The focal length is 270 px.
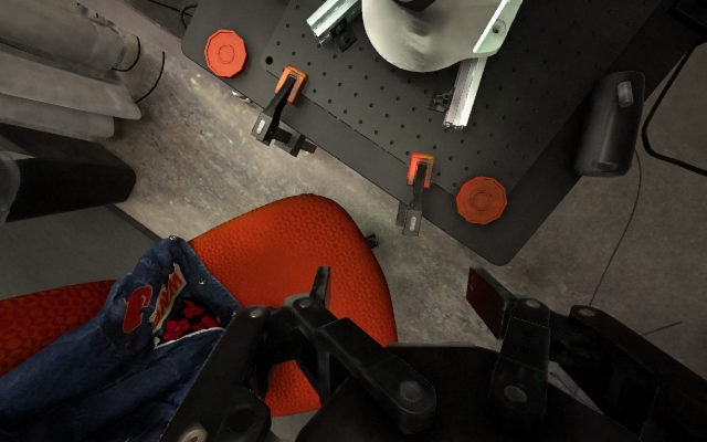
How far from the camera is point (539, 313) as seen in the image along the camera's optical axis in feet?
0.35

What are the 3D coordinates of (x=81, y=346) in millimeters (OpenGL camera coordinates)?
(-390, -180, -388)

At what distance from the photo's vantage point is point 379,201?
1129 millimetres

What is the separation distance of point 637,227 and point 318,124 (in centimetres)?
128.4

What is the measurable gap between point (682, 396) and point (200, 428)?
12.0 cm

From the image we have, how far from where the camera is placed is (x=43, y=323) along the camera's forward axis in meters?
0.40

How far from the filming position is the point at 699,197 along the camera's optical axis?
3.185ft

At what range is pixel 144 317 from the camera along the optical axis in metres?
0.49

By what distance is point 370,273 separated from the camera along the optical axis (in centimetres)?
61.5

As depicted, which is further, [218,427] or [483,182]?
[483,182]

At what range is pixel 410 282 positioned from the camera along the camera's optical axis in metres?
1.16

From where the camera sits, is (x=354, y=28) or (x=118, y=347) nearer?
(x=354, y=28)

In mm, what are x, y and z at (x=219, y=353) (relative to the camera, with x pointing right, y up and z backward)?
(-42, -41, -84)

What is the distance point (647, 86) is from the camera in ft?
1.08

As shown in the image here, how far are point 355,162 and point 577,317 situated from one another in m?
0.32

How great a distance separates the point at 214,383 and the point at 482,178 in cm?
35.5

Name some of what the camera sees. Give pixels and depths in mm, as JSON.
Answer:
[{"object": "black rounded cylinder", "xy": [605, 118], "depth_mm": 303}, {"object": "orange disc", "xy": [488, 203], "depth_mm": 352}]
